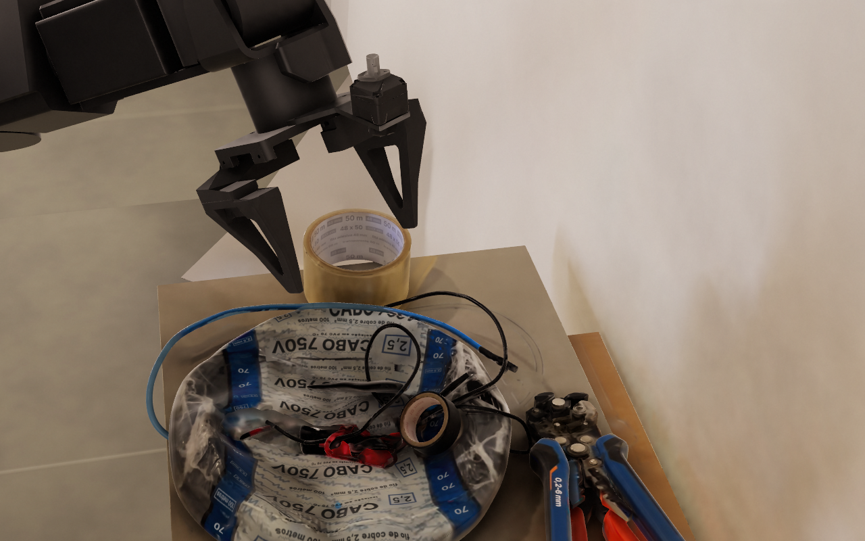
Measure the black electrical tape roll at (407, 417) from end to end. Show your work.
True span ≈ 4.3 cm
Endpoints: (404, 407), (455, 439)
Apparent span = sqrt((455 - 404)^2 + (439 - 407)^2) = 60 px
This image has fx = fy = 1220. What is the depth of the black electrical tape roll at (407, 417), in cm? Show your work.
Depth = focal length * true span / apparent span = 1220 * 4.3 / 60 = 87.4 cm
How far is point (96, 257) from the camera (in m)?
1.822
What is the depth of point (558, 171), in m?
1.086
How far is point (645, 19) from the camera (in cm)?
84.4
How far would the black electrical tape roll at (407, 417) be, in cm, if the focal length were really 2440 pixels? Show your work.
Depth = focal length * true span / apparent span = 2440 * 4.3 / 60 = 174.9 cm
